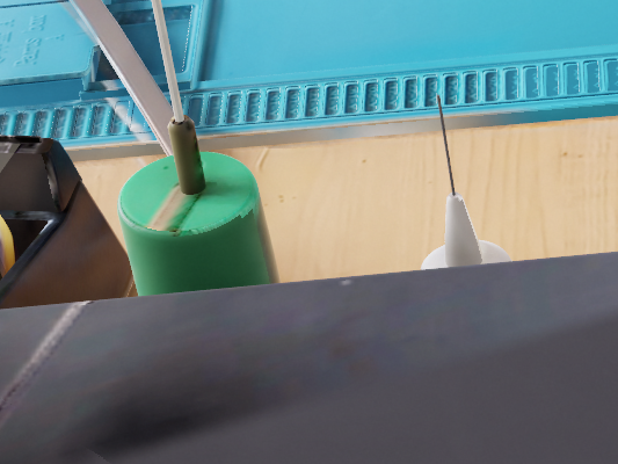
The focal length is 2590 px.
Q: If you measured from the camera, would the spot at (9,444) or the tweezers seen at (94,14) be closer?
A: The closer one is the spot at (9,444).
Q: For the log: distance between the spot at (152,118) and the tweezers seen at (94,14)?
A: Just about 58 mm.
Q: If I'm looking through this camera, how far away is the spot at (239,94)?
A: I'd say 849 mm.
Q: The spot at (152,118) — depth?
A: The camera is 831 mm from the spot at (152,118).
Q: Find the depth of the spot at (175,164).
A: Somewhere near 598 mm.
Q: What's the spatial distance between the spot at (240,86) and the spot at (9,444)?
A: My estimate is 330 mm.
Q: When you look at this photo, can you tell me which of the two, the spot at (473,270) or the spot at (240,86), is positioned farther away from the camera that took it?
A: The spot at (240,86) is further away.
